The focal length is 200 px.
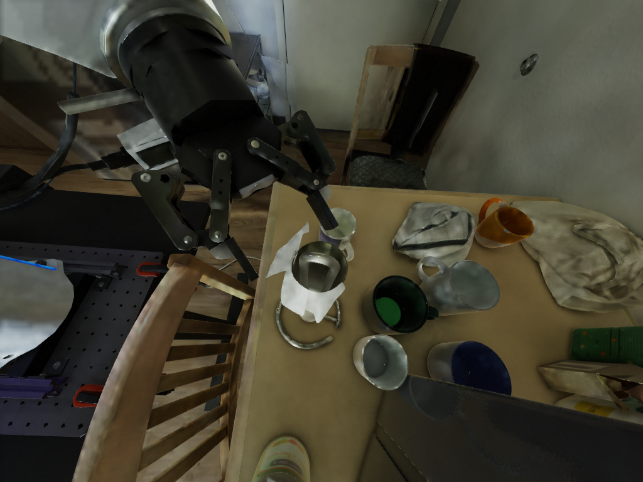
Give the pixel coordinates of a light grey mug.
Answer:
[474,293]

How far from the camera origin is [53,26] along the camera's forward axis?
103 millimetres

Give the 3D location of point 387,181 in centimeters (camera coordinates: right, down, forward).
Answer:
(33.5, -30.0, 100.6)

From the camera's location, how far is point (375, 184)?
991 millimetres

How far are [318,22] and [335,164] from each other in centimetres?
166.2

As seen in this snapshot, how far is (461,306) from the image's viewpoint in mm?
343

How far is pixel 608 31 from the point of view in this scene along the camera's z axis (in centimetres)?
55.0

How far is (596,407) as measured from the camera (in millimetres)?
333

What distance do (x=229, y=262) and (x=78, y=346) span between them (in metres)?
0.913

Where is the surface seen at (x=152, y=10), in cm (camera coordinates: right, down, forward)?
(-9.8, -13.3, 11.5)

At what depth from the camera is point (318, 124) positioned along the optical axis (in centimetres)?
181.9

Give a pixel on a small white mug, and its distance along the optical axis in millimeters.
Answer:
[377,351], 392 millimeters

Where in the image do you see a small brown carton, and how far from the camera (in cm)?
(604, 382), 31.5 cm

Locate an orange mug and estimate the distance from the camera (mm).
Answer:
(495,235), 465 mm

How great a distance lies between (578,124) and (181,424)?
186.8 centimetres

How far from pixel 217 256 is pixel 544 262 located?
728 mm

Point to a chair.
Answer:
(132, 402)

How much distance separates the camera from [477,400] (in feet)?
0.597

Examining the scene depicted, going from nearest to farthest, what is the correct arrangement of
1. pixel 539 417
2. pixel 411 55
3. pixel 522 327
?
pixel 539 417 < pixel 522 327 < pixel 411 55

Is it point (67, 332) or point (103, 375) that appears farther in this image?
point (67, 332)

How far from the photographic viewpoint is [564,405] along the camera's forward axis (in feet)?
1.190

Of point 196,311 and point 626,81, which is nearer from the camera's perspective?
point 626,81
